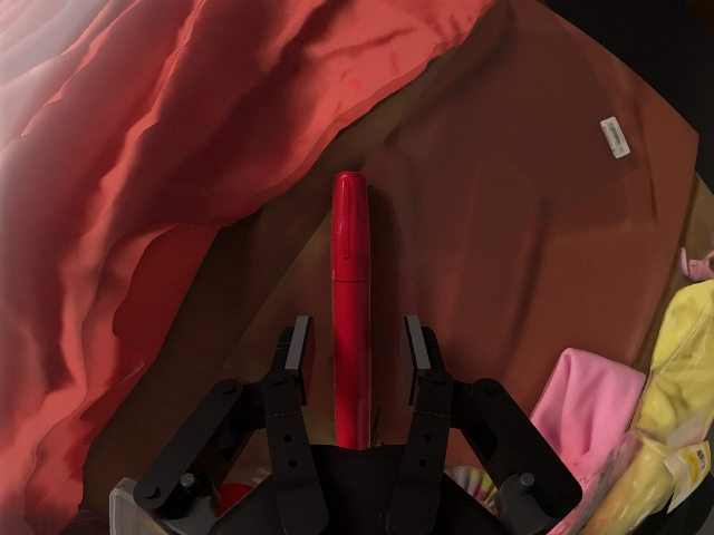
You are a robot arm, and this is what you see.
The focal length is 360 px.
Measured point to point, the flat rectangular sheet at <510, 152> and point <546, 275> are 7 cm apart.
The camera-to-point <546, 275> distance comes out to 19 cm.
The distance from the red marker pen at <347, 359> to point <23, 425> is 17 cm.
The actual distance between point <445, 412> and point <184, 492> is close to 9 cm.
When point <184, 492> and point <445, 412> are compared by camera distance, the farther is point <445, 412>.
